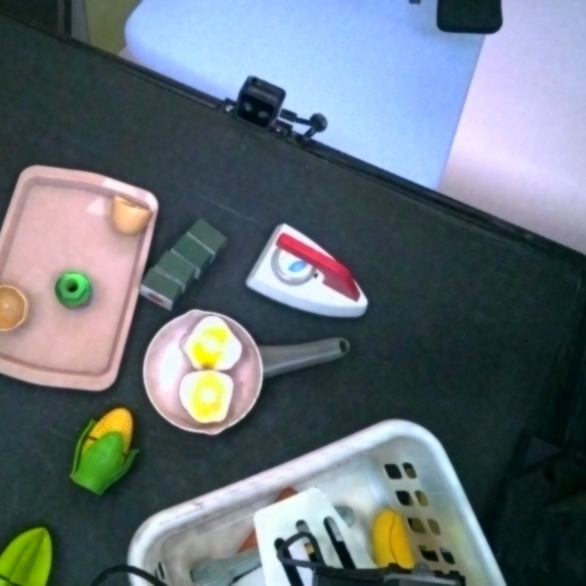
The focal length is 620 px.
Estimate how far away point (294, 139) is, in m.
0.711
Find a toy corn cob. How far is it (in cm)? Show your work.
Pixel: (97, 461)
Endpoints: (80, 485), (122, 435)
Span in pixels = sqrt((122 - 80)^2 + (485 - 435)^2) = 65 px
Real span ≈ 5.6 cm
Distance from the camera = focal length * real span / span in pixels = 620 * 5.6 / 65 = 53.4 cm
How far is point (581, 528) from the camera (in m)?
0.535
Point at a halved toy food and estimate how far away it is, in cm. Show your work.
Pixel: (216, 388)
Endpoints: (178, 396), (232, 396)
Span in pixels = 232 - 178 = 54 px
Real span ≈ 5.1 cm
Distance from the camera = focal length * real span / span in pixels = 620 * 5.1 / 54 = 58.6 cm
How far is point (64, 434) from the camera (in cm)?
60.1
